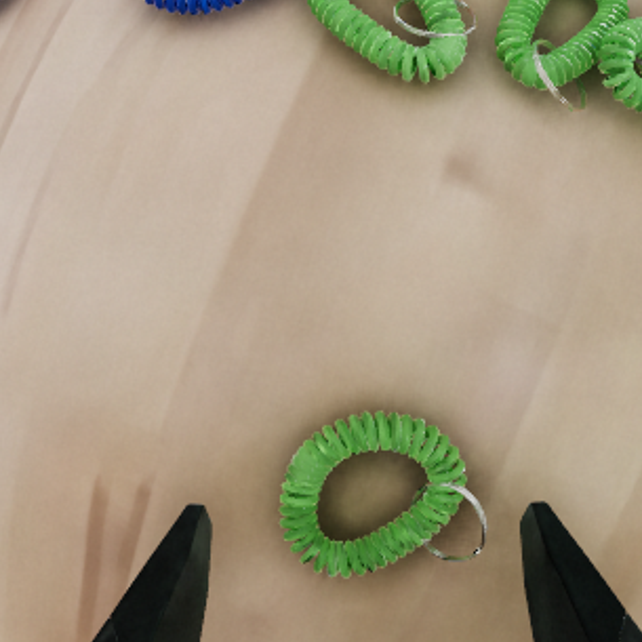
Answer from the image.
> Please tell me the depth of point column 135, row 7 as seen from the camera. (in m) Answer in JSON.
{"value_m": 0.138}
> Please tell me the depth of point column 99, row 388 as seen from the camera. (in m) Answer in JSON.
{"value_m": 0.140}
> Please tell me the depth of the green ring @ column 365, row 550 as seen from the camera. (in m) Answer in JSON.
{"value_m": 0.124}
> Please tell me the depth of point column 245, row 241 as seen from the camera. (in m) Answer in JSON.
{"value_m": 0.136}
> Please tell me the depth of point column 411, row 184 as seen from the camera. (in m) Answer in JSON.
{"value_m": 0.133}
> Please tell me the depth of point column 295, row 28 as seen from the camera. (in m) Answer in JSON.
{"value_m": 0.135}
